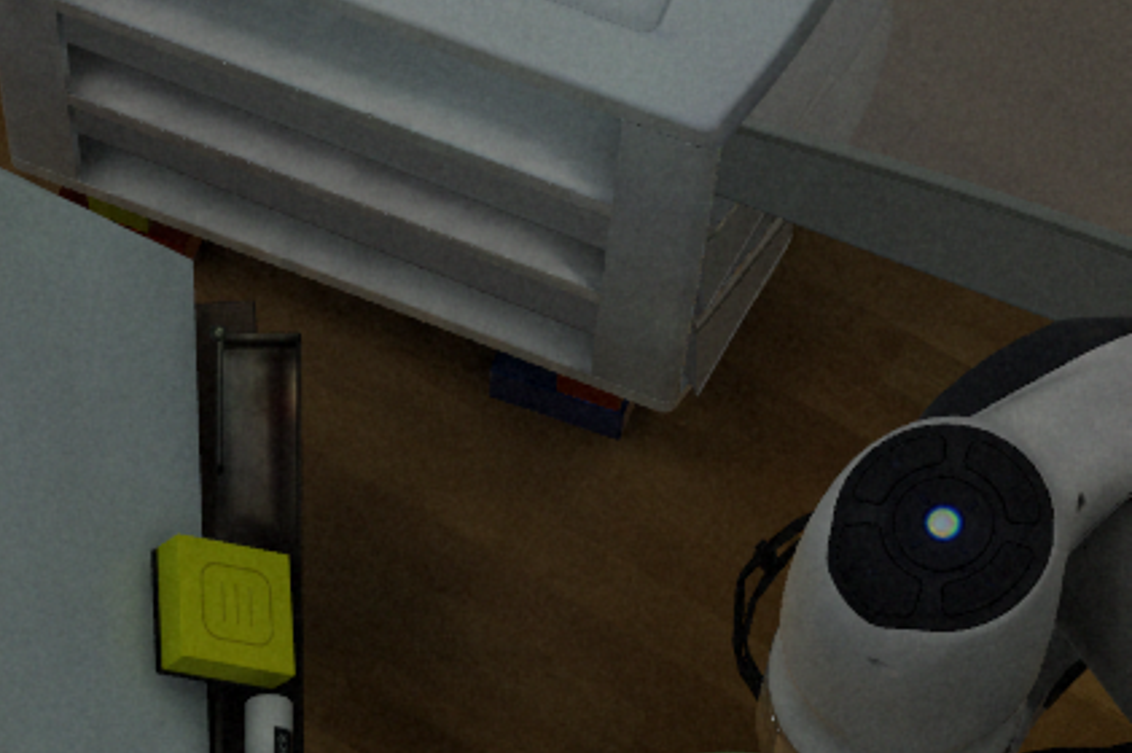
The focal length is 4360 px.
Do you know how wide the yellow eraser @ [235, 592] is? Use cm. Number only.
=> 5
